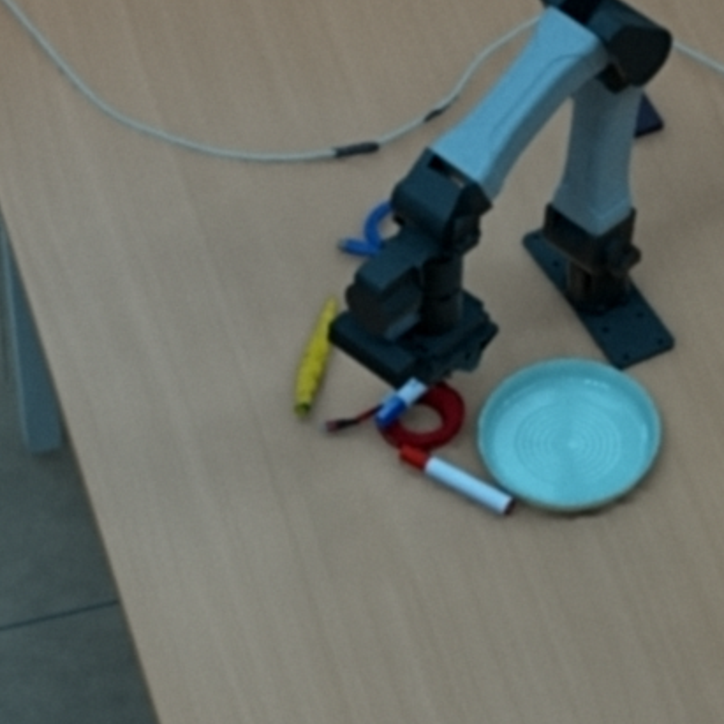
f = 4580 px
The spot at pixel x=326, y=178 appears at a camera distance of 4.8 meters.
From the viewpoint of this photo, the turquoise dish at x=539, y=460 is 4.5 meters away.
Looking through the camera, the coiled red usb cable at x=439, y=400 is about 4.6 meters away.
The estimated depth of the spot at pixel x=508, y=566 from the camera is 4.4 meters.
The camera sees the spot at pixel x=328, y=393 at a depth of 4.6 meters.
